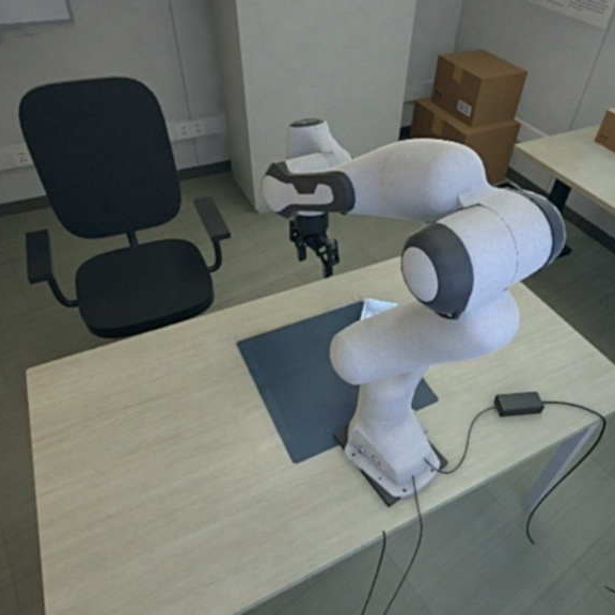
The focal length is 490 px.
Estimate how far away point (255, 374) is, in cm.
125.7
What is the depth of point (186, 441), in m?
1.114
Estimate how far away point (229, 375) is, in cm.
125.2
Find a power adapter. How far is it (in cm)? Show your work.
Location: (527, 403)
Edges: (497, 406), (542, 402)
Size in the image = √((542 − 497)² + (406 − 402)²) = 45 px
Physical size ≈ 11.3 cm
Distance from the camera = focal length × physical size / size in the image = 490 × 11.3 / 45 = 123.0 cm
